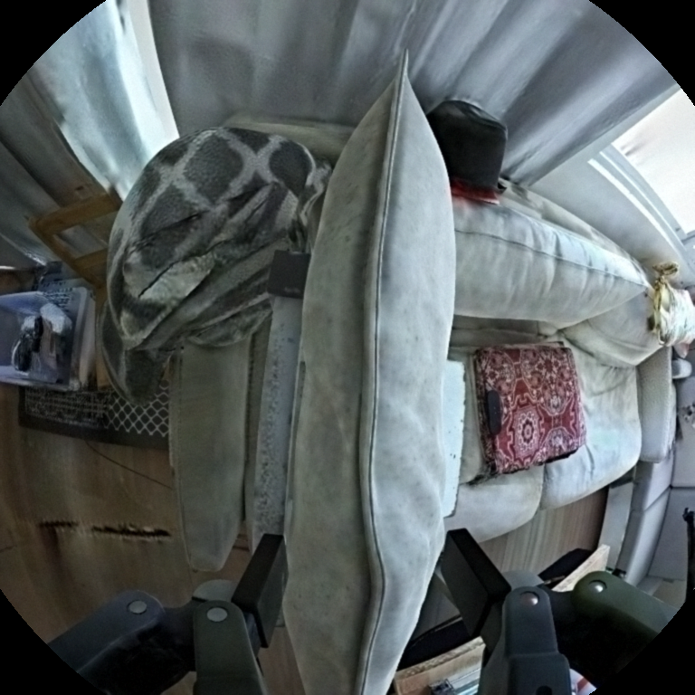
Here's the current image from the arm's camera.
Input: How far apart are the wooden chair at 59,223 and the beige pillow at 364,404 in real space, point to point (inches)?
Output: In the real scene, the wooden chair at 59,223 and the beige pillow at 364,404 are separated by 29.8 inches, point to point.
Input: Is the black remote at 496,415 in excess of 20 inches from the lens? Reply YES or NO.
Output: YES
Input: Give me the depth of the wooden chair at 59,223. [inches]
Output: The wooden chair at 59,223 appears at a camera distance of 14.7 inches.
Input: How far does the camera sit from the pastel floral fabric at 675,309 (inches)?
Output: In this image, the depth of the pastel floral fabric at 675,309 is roughly 22.5 inches.
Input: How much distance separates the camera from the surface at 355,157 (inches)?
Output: The camera sees the surface at 355,157 at a depth of 5.8 inches.
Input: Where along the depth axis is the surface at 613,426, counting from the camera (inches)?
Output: The surface at 613,426 is at a depth of 35.9 inches.
